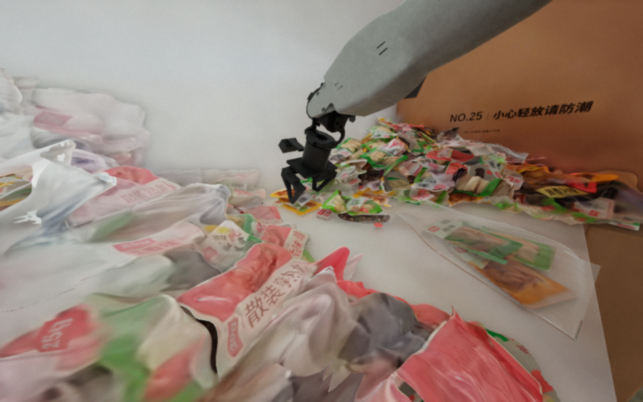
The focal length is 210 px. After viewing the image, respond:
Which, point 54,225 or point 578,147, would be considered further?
point 578,147

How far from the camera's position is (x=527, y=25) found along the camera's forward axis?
0.554 meters

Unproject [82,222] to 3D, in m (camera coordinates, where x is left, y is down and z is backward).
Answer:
(0.239, 0.021, -0.208)

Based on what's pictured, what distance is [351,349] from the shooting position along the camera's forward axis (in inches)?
6.70

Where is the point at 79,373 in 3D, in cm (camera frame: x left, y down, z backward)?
(15.1, 10.8, -13.0)

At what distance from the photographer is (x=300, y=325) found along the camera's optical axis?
0.176m

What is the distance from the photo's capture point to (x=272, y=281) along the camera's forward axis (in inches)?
8.52

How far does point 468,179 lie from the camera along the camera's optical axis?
1.669 ft

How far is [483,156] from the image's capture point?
0.555m

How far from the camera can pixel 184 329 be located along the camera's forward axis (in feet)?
0.495

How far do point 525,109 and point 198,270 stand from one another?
2.887ft

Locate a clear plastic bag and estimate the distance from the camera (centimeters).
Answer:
[540,291], 24.7 centimeters

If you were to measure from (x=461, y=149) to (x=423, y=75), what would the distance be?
447mm

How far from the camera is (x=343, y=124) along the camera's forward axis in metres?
0.389

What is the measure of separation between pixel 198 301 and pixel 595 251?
0.686 m

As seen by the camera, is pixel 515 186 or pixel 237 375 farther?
pixel 515 186

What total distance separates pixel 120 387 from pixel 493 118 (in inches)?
36.56

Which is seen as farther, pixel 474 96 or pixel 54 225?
pixel 474 96
